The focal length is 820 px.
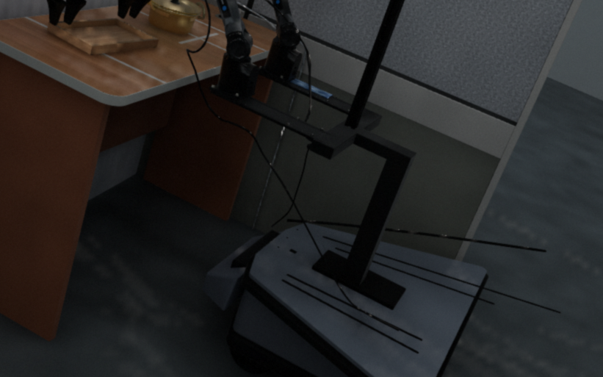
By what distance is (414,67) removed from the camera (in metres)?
2.73

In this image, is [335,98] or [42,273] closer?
[42,273]

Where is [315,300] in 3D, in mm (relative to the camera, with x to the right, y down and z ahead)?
(38, 302, 2206)

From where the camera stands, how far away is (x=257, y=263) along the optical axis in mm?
2284

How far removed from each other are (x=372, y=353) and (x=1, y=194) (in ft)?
3.39

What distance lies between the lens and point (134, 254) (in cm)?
271.3

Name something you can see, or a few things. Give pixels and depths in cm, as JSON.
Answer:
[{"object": "wooden tray", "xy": [97, 33], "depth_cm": 221.5}, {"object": "gold pot", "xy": [159, 20], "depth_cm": 243.9}]

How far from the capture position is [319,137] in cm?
207.8

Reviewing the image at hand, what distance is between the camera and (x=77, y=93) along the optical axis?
194.6 centimetres

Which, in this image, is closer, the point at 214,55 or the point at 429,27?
the point at 214,55

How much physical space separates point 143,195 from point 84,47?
3.557ft

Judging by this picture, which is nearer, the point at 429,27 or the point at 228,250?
the point at 429,27

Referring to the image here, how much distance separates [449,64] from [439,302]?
79.6 cm

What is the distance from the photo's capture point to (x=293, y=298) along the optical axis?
85.87 inches

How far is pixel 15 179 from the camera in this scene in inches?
82.51

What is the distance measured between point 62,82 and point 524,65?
1.45m

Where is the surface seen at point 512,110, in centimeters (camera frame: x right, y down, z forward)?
(68.7, -25.4, 265.9)

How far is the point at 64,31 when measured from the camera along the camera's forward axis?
2098mm
